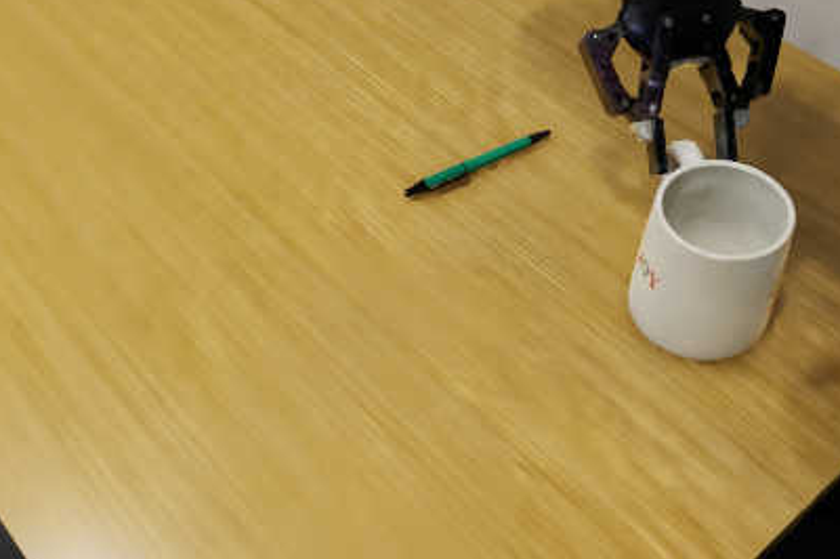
(1) Let me know the length of the white mug. A rough figure will do. Say it as you would aloud.
Solution: Fourteen centimetres.
(2) Does the white mug fit in 3.9 centimetres of space side to side? Yes or no?
Solution: No.
(3) Estimate the camera's range to the white mug. A rough figure will do. Say it as you would aloud.
Solution: Seventy-two centimetres.
